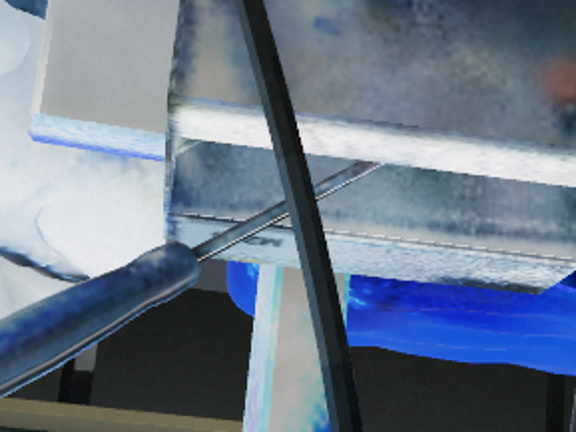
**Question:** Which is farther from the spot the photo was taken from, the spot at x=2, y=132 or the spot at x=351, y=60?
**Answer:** the spot at x=2, y=132

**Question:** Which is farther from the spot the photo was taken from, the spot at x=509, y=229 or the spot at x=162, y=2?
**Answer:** the spot at x=162, y=2

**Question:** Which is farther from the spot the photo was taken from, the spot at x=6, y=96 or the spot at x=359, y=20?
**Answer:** the spot at x=6, y=96

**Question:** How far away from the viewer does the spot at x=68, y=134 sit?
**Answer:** approx. 18.4 inches

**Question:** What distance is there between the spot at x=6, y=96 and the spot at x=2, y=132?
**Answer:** approx. 0.5 inches

